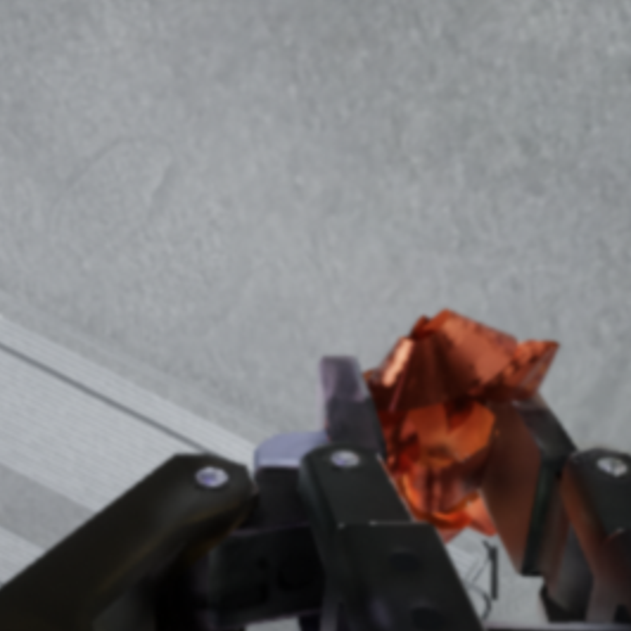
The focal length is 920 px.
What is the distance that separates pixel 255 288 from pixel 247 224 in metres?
0.026

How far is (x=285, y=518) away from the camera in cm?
12.0

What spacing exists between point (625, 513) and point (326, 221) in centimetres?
24.7

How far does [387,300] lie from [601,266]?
7.8 centimetres

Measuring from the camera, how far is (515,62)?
323 mm

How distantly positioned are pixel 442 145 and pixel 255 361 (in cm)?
11.5

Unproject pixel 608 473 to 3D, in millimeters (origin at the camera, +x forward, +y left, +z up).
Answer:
(127, -39, -21)

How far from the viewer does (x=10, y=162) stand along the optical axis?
36.7cm

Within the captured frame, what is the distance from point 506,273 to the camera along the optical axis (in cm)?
34.9

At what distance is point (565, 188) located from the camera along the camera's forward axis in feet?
1.101

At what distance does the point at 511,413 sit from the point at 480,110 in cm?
20.1

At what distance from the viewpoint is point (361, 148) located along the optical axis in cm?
34.2

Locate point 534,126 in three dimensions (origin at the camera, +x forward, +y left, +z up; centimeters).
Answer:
(33.0, -7.5, 6.5)

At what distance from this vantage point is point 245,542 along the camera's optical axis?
117mm

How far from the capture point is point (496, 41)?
12.59 inches

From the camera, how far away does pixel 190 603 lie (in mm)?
119

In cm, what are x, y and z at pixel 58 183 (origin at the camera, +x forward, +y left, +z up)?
(36.7, 10.4, 5.3)
